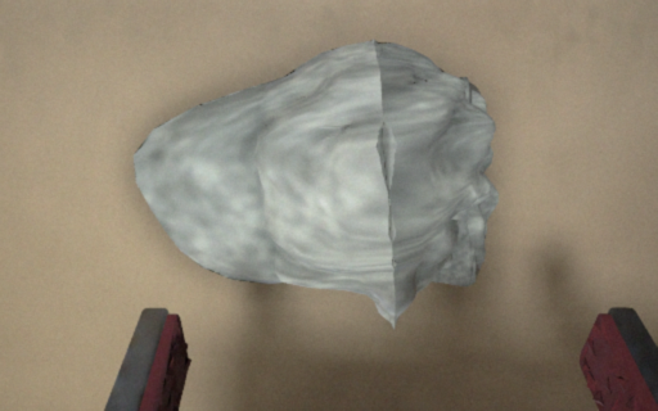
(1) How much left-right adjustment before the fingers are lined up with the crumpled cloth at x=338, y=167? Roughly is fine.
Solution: 1 centimetre left
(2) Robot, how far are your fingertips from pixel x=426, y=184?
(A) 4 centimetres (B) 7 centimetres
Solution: (A) 4 centimetres
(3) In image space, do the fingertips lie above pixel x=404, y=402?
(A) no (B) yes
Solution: (B) yes
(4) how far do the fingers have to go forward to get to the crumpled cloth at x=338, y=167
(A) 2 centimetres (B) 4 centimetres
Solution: (B) 4 centimetres
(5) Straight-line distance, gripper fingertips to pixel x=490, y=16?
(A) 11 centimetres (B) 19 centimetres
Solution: (A) 11 centimetres
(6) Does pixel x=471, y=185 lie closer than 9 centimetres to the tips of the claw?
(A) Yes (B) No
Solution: (A) Yes
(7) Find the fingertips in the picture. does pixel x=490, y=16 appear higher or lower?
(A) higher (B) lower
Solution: (A) higher
